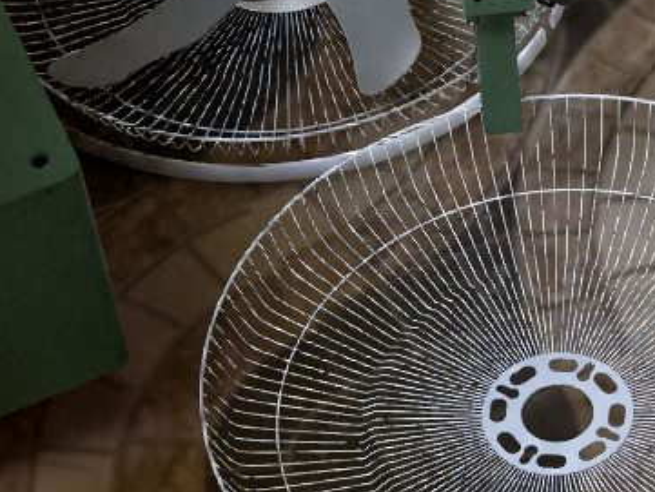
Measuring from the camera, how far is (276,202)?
2.497 metres

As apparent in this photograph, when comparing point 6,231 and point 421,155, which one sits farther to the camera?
point 421,155

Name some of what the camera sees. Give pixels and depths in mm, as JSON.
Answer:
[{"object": "white wire fan cage", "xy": [521, 434], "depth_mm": 2288}]

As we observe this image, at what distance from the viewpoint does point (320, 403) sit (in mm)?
2393

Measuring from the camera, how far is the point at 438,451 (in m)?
2.360

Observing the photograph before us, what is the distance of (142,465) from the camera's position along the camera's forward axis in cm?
238.0

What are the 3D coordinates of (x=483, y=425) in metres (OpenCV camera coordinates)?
(0.094, 0.108, 2.295)

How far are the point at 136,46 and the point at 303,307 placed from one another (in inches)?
8.94

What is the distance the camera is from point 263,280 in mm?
2458

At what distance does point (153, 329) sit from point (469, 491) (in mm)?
245

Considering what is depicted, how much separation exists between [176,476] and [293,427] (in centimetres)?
7.9

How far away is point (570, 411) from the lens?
236.7cm

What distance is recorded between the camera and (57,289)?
89.34 inches

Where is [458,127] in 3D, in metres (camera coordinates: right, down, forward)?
(0.086, -0.078, 2.517)

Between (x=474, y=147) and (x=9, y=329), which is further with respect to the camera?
(x=474, y=147)

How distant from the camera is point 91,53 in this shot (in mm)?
2542

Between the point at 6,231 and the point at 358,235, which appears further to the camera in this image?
the point at 358,235

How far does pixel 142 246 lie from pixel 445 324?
0.214 meters
